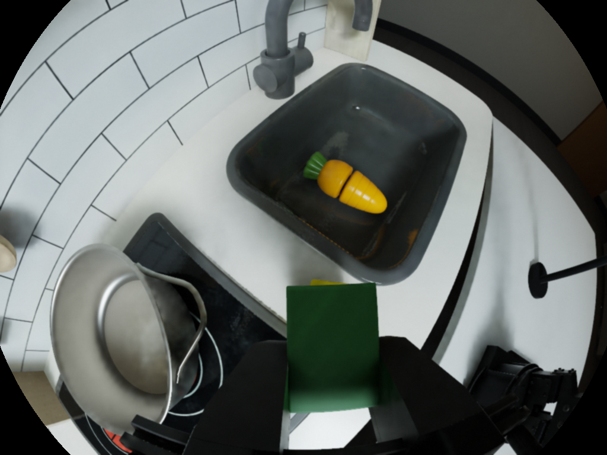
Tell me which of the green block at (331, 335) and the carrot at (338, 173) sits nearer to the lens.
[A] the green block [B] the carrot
[A] the green block
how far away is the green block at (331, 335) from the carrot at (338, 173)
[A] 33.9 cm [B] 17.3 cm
[B] 17.3 cm
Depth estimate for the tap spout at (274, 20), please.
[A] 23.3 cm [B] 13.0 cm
[B] 13.0 cm
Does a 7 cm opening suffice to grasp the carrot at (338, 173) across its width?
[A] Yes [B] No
[A] Yes
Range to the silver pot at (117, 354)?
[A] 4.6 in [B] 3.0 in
[A] 4.6 in
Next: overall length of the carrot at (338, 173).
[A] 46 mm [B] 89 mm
[B] 89 mm
